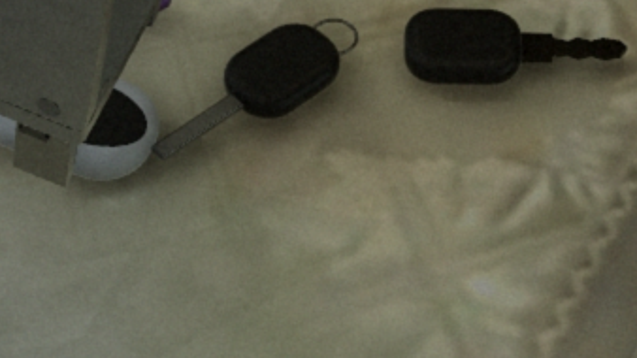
<question>Please tell me the depth of the black car key @ [479, 44] as seen from the camera.
1: 11.0 inches
2: 20.9 inches</question>
<answer>2: 20.9 inches</answer>
<question>If I drew a straight line from the black key fob @ [308, 61] to the black car key @ [479, 44], how long would it be?
1: 2.0 inches
2: 6.0 inches
3: 1.2 inches
4: 3.5 inches</question>
<answer>1: 2.0 inches</answer>
<question>Tell me the distance between the camera and the spot at [59, 151].
1: 18.3 inches
2: 36.0 inches
3: 71.0 inches
4: 9.3 inches</question>
<answer>1: 18.3 inches</answer>
<question>Could you work out the distance between the spot at [136, 155] and the spot at [468, 48]?
1: 1.1 inches
2: 4.1 inches
3: 2.1 inches</question>
<answer>2: 4.1 inches</answer>
<question>Are the camera and the black key fob @ [308, 61] more than 10 inches apart?
1: No
2: Yes</question>
<answer>2: Yes</answer>
<question>how far away is the spot at [119, 81] from the camera in this shot
1: 20.4 inches
2: 5.4 inches
3: 10.5 inches</question>
<answer>1: 20.4 inches</answer>
<question>Depth reading at the spot at [541, 57]?
1: 42.4 inches
2: 20.9 inches</question>
<answer>2: 20.9 inches</answer>
<question>Report the depth value at the spot at [276, 65].
1: 20.7 inches
2: 9.8 inches
3: 4.6 inches
4: 43.7 inches</question>
<answer>1: 20.7 inches</answer>
